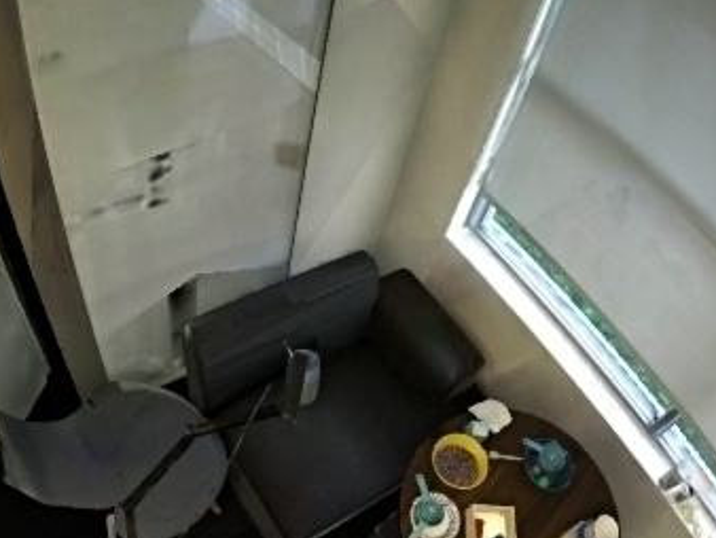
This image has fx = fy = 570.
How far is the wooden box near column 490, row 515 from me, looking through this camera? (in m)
about 1.55 metres
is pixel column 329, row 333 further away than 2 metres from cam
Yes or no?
yes
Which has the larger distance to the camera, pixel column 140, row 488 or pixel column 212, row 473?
pixel column 212, row 473
